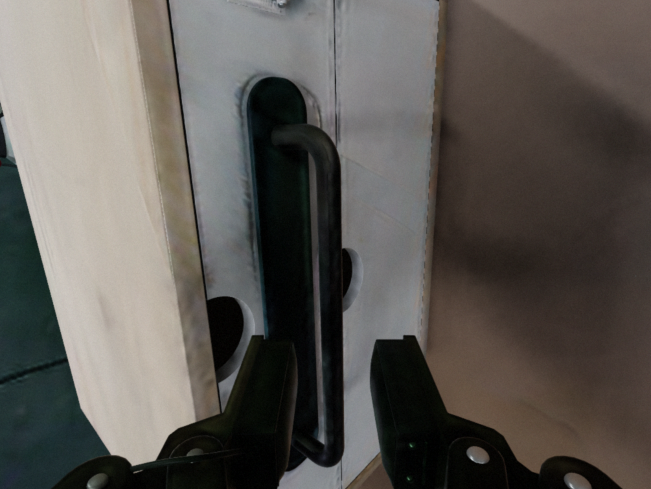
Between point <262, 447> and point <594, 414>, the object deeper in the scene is point <594, 414>.
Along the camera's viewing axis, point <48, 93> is 194 millimeters out.
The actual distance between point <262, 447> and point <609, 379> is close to 239 millimeters.
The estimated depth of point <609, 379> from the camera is 234 millimeters.
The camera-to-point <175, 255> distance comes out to 139 millimeters.
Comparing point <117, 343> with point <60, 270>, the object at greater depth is point <60, 270>.
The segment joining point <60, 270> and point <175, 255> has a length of 199 millimeters.
